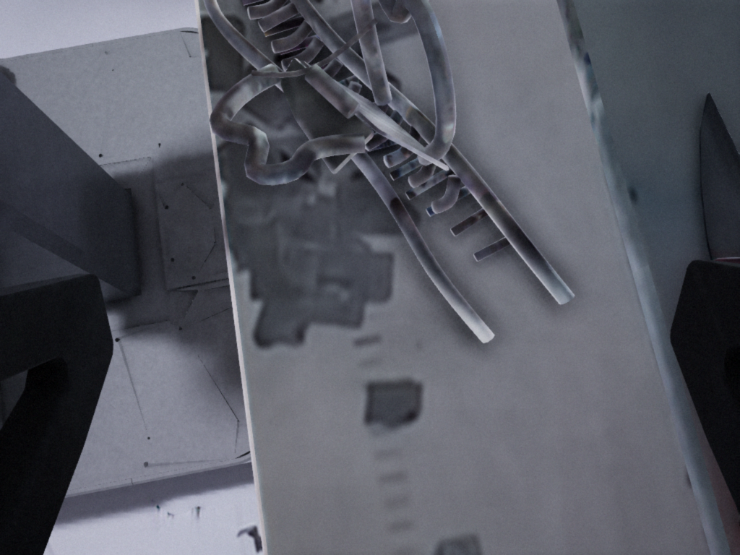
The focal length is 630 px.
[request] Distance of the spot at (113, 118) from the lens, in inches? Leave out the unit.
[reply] 28.1
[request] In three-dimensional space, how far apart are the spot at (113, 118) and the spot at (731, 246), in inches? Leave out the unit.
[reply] 27.6
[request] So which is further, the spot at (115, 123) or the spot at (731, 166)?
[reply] spot at (115, 123)
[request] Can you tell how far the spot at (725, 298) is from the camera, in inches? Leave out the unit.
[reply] 3.3
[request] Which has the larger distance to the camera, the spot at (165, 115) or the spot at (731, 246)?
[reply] spot at (165, 115)
